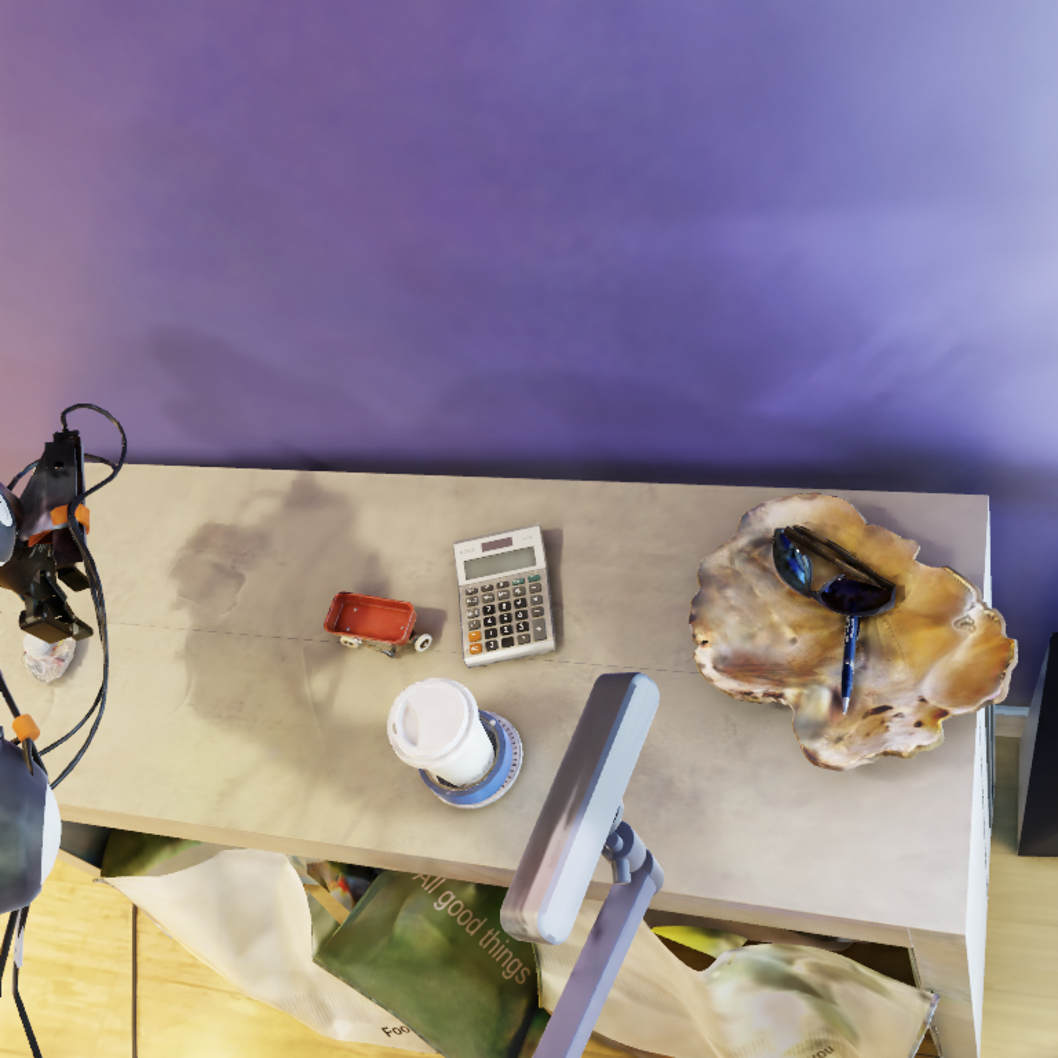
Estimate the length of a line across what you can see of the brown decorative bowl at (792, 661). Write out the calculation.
Real span ~ 28.2 cm
Edges: (725, 542), (949, 717)
Apparent span = sqrt((949 - 725)**2 + (717 - 542)**2) = 284 px
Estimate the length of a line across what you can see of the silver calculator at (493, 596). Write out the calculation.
Real span ~ 10.1 cm
Edges: (458, 600), (549, 590)
Apparent span = sqrt((549 - 458)**2 + (600 - 590)**2) = 92 px
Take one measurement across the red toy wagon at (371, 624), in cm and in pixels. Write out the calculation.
Real span ~ 11.6 cm
Edges: (326, 617), (428, 634)
Apparent span = sqrt((428 - 326)**2 + (634 - 617)**2) = 103 px
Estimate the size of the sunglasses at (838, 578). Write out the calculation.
Real span ~ 13.3 cm
Edges: (771, 544), (892, 607)
Apparent span = sqrt((892 - 771)**2 + (607 - 544)**2) = 136 px
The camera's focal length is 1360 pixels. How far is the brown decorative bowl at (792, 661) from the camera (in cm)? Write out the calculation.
Depth = focal length * real span / apparent span = 1360 * 28.2 / 284 = 135.0 cm
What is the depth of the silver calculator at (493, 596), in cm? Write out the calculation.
Depth = focal length * real span / apparent span = 1360 * 10.1 / 92 = 149.3 cm
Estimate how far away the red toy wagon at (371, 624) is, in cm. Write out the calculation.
Depth = focal length * real span / apparent span = 1360 * 11.6 / 103 = 153.2 cm
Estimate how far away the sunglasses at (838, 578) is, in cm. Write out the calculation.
Depth = focal length * real span / apparent span = 1360 * 13.3 / 136 = 133.0 cm
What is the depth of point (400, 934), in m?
1.785
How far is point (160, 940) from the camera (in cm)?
223.8
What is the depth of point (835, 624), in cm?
133.8
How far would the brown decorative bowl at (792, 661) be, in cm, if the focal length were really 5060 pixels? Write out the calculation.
Depth = focal length * real span / apparent span = 5060 * 28.2 / 284 = 502.4 cm
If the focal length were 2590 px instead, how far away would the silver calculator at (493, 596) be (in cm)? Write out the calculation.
Depth = focal length * real span / apparent span = 2590 * 10.1 / 92 = 284.3 cm
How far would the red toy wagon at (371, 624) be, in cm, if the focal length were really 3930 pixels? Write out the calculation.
Depth = focal length * real span / apparent span = 3930 * 11.6 / 103 = 442.6 cm
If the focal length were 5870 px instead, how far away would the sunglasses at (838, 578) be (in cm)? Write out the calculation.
Depth = focal length * real span / apparent span = 5870 * 13.3 / 136 = 574.1 cm
